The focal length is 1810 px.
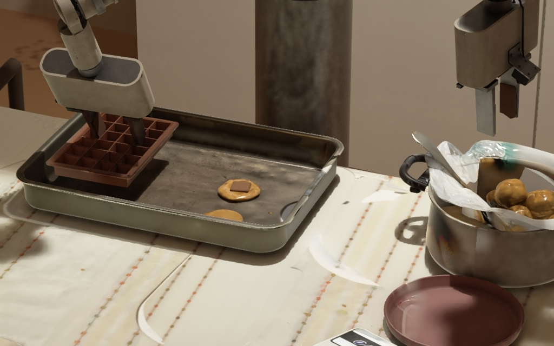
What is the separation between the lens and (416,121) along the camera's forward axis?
4112mm

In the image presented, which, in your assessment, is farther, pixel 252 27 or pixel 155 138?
pixel 252 27

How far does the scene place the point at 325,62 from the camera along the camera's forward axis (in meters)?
2.87

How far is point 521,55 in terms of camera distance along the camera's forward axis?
2.34 meters

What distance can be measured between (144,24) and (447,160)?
6.171ft

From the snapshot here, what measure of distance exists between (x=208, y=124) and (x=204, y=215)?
0.974ft

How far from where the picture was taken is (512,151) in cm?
257.4

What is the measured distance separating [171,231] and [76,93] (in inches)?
9.43

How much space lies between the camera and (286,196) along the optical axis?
2.65 meters

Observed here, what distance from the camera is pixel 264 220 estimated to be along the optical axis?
2.59 meters

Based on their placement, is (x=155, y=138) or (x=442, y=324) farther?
(x=155, y=138)

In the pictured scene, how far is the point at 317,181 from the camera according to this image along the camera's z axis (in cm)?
259.4

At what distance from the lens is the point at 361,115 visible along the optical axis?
416.9 cm

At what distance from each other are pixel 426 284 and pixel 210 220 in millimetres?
312

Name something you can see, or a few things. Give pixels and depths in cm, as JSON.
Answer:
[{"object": "metal utensil", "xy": [427, 144], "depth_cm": 253.9}, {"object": "dough ball", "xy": [545, 200], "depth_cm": 248.4}, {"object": "tan dough disc", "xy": [235, 186], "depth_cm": 265.4}]

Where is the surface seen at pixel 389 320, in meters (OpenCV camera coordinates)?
(0.146, 0.192, 2.357)

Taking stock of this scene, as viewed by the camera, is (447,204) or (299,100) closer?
(447,204)

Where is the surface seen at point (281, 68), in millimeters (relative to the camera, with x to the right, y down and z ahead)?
(6, -166, 2877)
